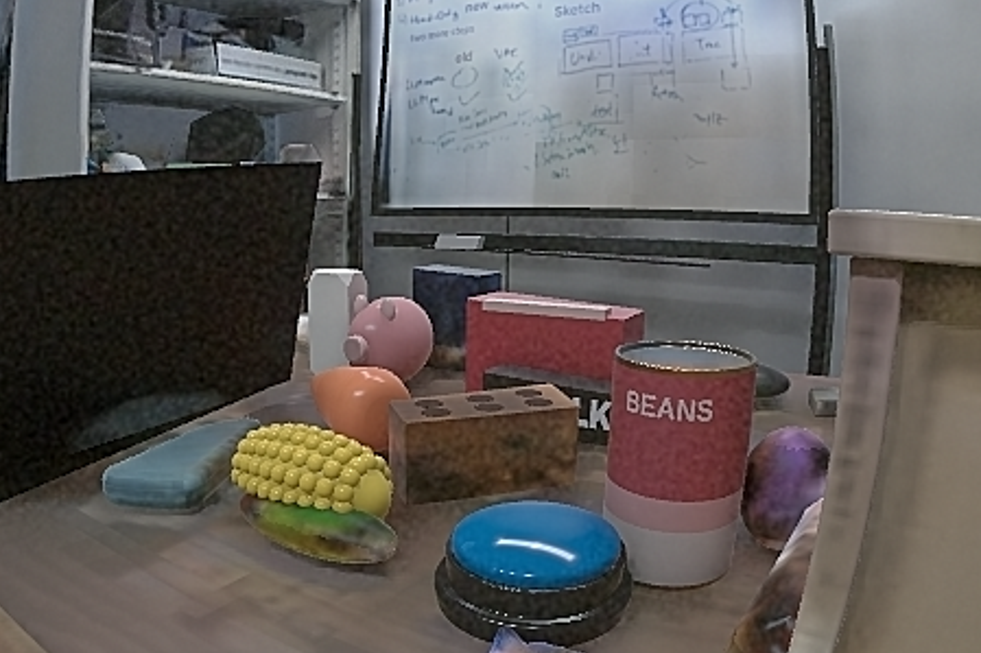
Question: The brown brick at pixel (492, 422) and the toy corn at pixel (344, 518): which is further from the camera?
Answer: brown brick

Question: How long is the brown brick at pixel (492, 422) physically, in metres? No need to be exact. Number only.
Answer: 0.11

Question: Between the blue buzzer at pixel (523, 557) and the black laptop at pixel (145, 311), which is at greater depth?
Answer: black laptop

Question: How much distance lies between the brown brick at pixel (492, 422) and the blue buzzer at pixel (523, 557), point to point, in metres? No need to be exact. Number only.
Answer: 0.14

